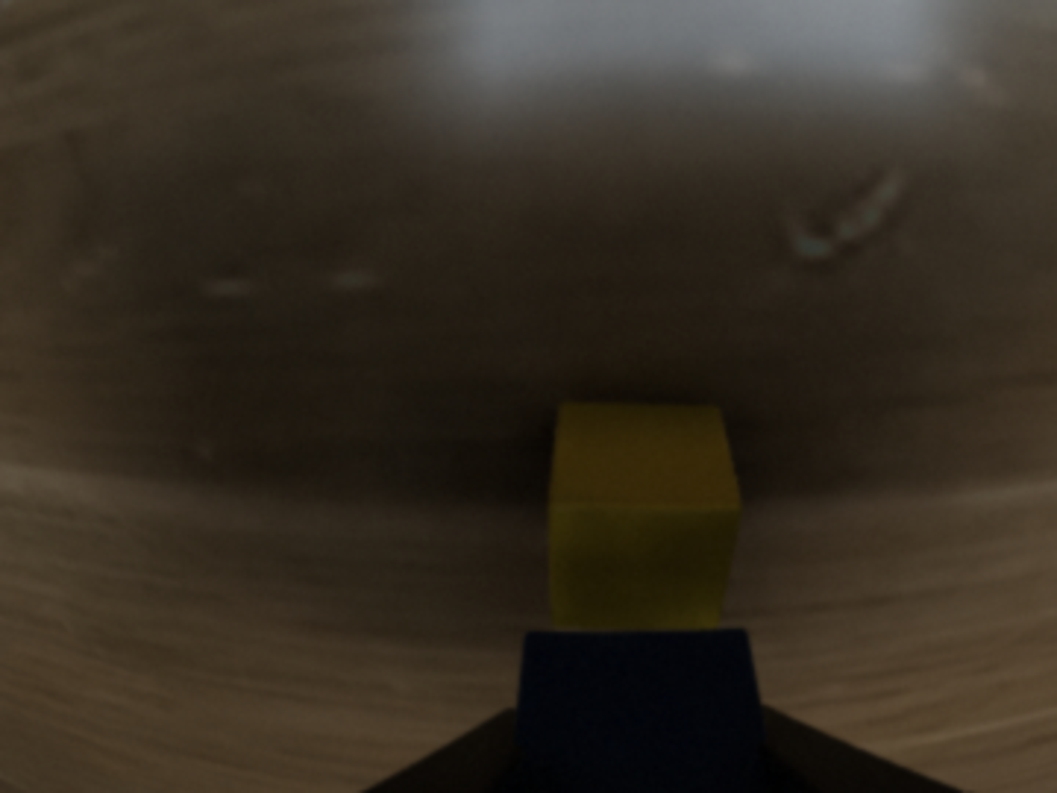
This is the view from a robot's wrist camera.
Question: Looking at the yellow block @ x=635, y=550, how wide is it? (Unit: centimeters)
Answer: 2.7

